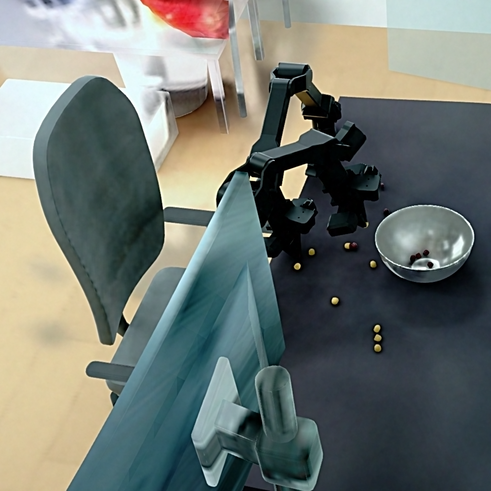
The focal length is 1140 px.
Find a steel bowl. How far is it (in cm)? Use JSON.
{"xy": [420, 221], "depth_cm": 254.6}
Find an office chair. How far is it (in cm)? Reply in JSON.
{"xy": [101, 129], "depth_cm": 274.9}
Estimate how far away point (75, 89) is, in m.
2.643
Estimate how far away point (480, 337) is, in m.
2.344
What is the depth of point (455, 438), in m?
2.162
